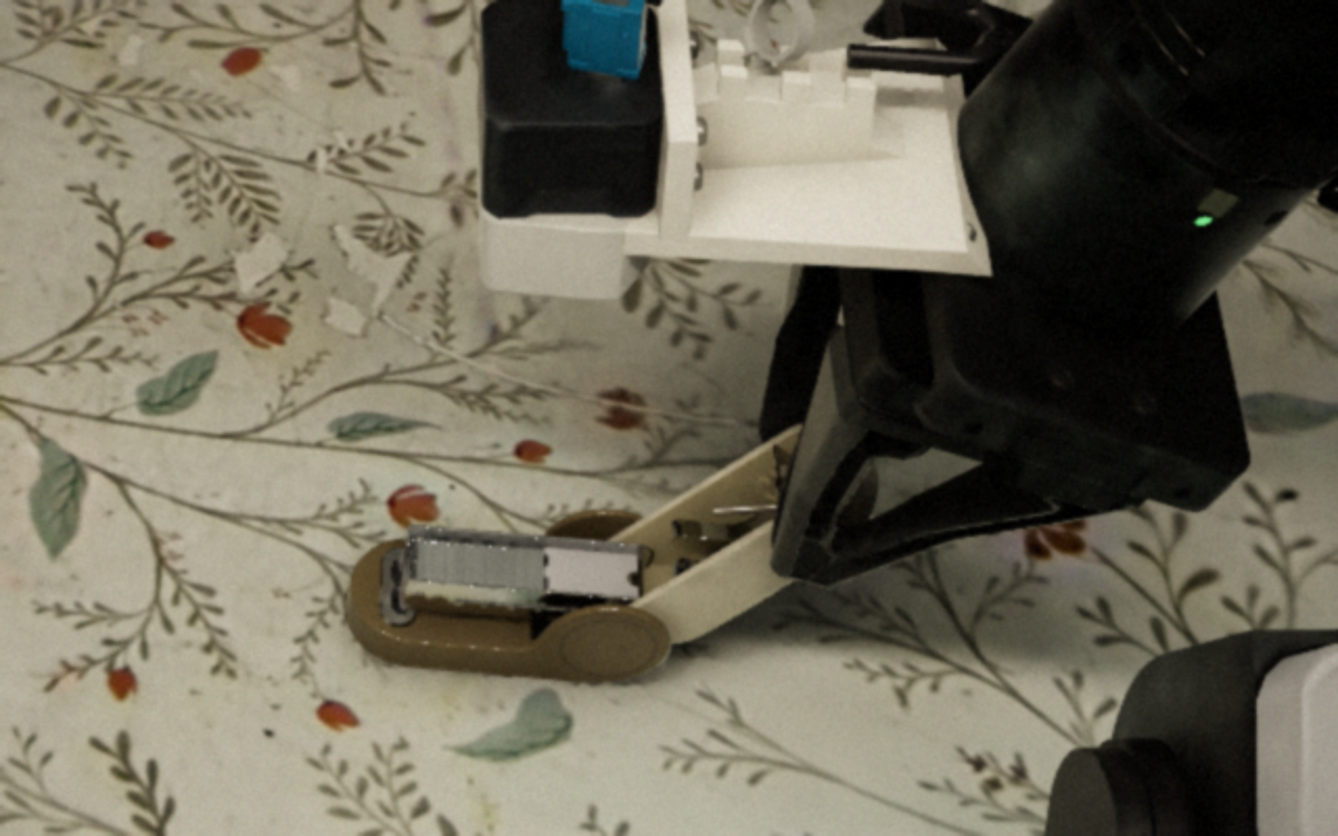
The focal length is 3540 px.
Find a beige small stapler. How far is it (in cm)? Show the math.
Position in the image: (697, 571)
Endpoints: (572, 514), (615, 680)
Size in pixels = √((615 - 572)² + (680 - 514)²) = 171 px
Real size ≈ 3.6 cm
Depth = focal length · real size / size in pixels = 3540 · 3.6 / 171 = 74.5 cm
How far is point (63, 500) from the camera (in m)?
0.746
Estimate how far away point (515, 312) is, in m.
0.805
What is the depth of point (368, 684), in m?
0.734
